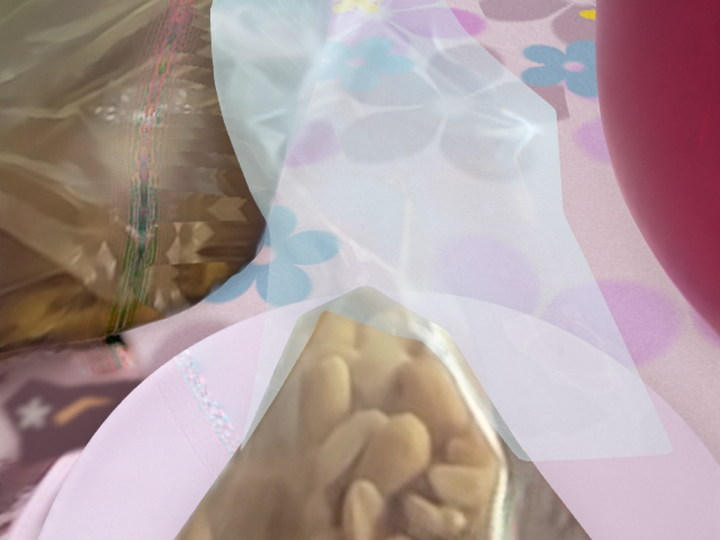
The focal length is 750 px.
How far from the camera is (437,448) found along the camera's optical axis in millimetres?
102

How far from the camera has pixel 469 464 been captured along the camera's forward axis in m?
0.101

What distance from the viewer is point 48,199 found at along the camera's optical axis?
0.665ft

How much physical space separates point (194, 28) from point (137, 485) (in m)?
0.126

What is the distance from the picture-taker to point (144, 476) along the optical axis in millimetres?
160

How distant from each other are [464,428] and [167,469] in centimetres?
8.3

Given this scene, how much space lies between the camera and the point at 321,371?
0.117 meters

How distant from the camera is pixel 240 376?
178 millimetres

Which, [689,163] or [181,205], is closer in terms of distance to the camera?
[689,163]

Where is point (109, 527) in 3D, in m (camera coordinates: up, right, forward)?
(-0.052, -0.051, 0.152)

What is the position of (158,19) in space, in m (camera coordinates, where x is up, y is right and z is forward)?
(0.069, -0.056, 0.208)

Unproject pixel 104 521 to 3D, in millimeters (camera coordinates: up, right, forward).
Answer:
(-51, -52, 153)

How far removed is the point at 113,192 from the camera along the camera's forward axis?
0.681ft

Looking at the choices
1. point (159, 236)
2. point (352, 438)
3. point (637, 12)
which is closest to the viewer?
point (352, 438)

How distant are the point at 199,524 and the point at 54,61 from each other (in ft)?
0.502

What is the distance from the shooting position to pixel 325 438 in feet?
0.356

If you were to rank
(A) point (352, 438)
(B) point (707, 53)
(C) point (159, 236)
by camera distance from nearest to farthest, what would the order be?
(A) point (352, 438) < (B) point (707, 53) < (C) point (159, 236)

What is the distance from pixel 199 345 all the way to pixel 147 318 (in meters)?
0.049

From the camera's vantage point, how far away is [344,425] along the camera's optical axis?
0.108 meters

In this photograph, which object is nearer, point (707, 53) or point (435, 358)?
point (435, 358)

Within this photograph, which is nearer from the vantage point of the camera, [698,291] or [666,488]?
[666,488]

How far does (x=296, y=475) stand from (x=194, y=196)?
132 millimetres

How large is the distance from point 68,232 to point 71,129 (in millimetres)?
30
